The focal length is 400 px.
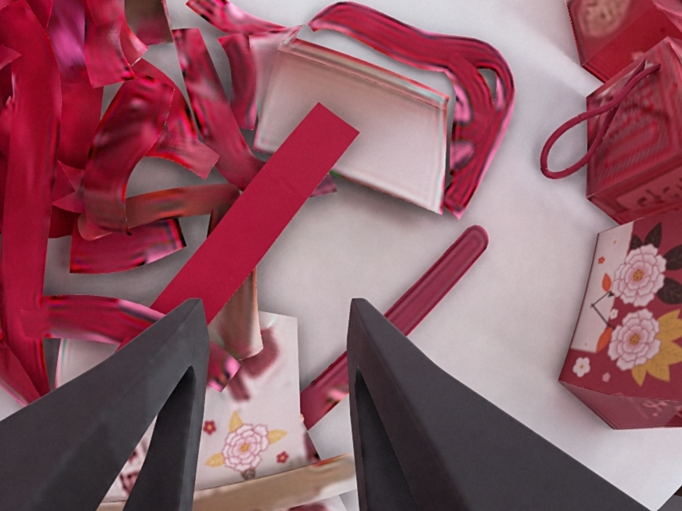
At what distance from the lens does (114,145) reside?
12.6cm

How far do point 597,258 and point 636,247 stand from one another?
0.028 meters

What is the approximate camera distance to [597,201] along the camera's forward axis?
0.712ft

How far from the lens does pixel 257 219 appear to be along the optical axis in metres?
0.139

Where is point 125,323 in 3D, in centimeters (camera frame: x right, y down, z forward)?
(-7.3, 2.3, 12.1)

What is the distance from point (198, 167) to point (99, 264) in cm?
5.6

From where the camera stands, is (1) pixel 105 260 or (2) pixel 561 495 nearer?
(2) pixel 561 495

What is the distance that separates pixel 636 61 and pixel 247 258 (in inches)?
10.89

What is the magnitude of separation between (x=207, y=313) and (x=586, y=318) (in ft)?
0.634

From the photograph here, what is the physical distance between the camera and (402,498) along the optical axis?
0.207ft

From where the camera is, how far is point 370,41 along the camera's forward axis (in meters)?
0.197

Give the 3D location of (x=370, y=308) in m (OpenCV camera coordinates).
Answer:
(0.006, 0.010, 0.076)

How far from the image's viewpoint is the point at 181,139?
0.500 ft

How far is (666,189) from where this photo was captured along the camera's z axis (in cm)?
17.5

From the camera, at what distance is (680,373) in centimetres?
12.7

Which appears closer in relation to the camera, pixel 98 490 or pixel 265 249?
pixel 98 490

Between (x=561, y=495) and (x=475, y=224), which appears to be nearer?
(x=561, y=495)
